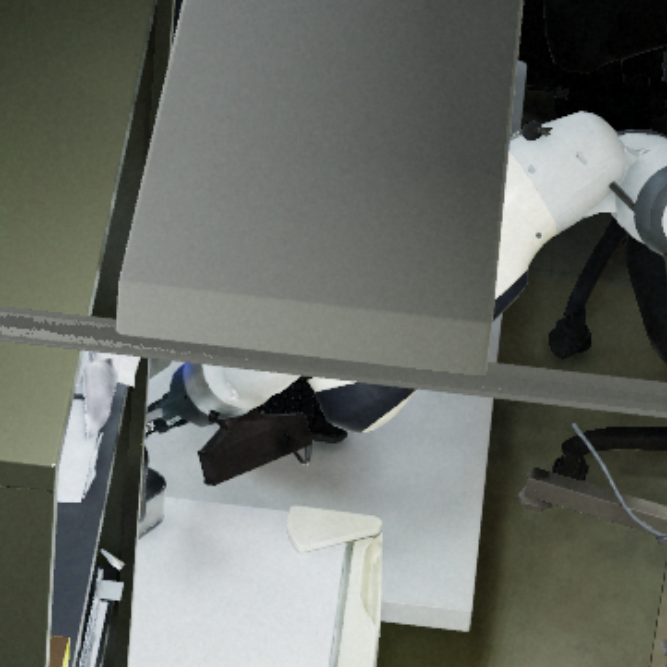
What is the distance between the camera and the spot at (x=551, y=488)? Round it.
4.0 m.

What is the distance between the camera and the spot at (x=257, y=560)? Round it.
4.6 m.

What is the distance between the camera and the spot at (x=618, y=577)? Round it.
5.9 m.

What is the distance between the camera and the spot at (x=610, y=438)? Round it.
6.0 m.

What is the distance between the camera and the spot at (x=538, y=547)? Round it.
6.0 m.

What is the distance between the camera and the spot at (x=568, y=654)? Round it.
5.8 m.

How far does the camera sit from the spot at (x=220, y=472)? Round it.
4.2 m.

